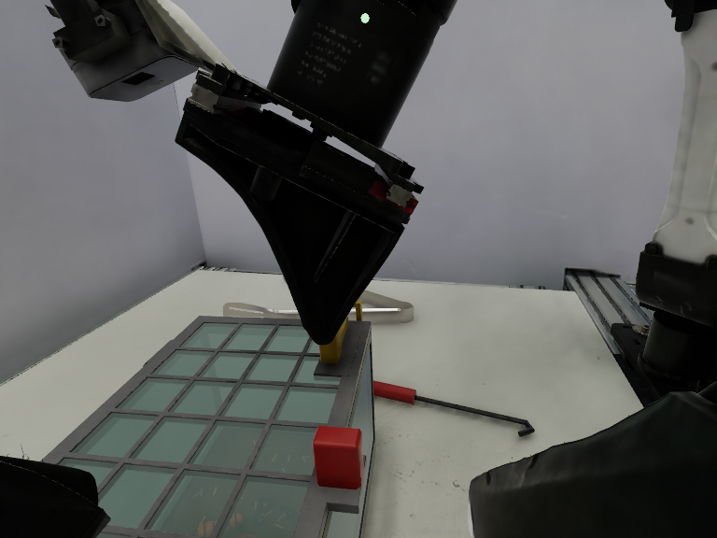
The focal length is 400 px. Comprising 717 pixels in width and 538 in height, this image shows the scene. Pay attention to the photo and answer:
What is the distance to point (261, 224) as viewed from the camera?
0.575 feet

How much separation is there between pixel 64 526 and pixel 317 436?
0.316 ft

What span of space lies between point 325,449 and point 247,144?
128 millimetres

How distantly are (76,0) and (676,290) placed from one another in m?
0.464

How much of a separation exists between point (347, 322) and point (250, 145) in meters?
0.169

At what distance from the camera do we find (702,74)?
297 millimetres

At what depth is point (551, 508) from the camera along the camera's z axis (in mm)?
57

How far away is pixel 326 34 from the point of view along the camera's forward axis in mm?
147

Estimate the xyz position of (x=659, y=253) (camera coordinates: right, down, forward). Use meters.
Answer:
(0.280, -0.014, 0.368)

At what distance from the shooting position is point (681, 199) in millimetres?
337

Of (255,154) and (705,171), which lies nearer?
(255,154)

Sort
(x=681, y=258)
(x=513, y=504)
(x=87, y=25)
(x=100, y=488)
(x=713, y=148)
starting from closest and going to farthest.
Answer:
(x=513, y=504)
(x=87, y=25)
(x=100, y=488)
(x=713, y=148)
(x=681, y=258)

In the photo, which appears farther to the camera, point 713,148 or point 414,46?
point 713,148

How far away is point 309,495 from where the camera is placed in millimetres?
168

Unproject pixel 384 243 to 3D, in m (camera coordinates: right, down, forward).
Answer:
(0.012, -0.012, 0.181)

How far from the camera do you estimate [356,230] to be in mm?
191

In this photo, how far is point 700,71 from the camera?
29.7cm
